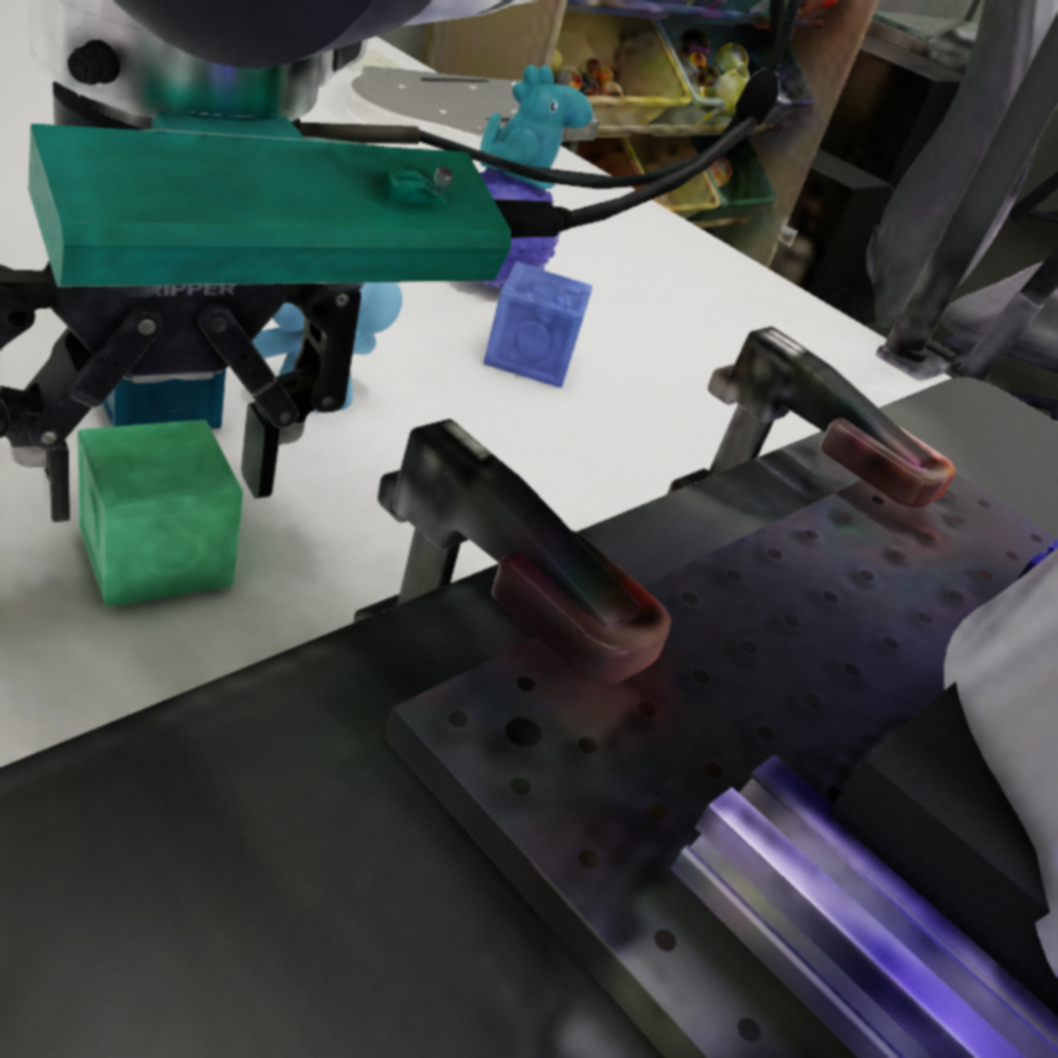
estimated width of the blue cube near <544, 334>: 5.4 cm.
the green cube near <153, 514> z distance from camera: 40.9 cm.
